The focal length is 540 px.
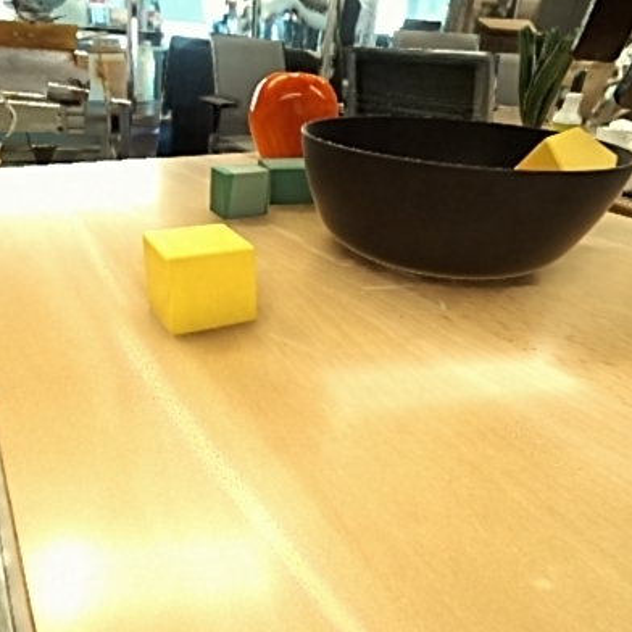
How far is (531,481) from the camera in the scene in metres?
0.170

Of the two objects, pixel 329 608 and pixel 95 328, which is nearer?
pixel 329 608

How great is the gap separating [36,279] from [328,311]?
144 mm

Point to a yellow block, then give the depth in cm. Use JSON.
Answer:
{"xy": [218, 276], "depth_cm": 21.8}

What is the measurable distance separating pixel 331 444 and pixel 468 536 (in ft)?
0.144

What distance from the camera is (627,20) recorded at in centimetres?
28.5

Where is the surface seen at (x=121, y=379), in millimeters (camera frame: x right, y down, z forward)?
(-71, 23, 184)

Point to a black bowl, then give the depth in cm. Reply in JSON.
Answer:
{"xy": [387, 174], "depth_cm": 25.4}

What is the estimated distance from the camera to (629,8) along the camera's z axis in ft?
0.927

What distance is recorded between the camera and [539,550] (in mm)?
148

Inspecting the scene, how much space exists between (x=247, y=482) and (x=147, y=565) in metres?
0.036

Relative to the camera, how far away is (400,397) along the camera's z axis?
19.9 cm

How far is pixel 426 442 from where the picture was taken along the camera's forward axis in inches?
7.04

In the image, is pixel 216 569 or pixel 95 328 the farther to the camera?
pixel 95 328

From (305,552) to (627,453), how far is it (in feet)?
0.368

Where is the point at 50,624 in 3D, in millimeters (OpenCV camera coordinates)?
(-56, 65, 107)

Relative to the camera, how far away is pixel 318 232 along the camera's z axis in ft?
1.150

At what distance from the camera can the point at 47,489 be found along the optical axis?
0.136m

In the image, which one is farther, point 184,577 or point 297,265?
point 297,265
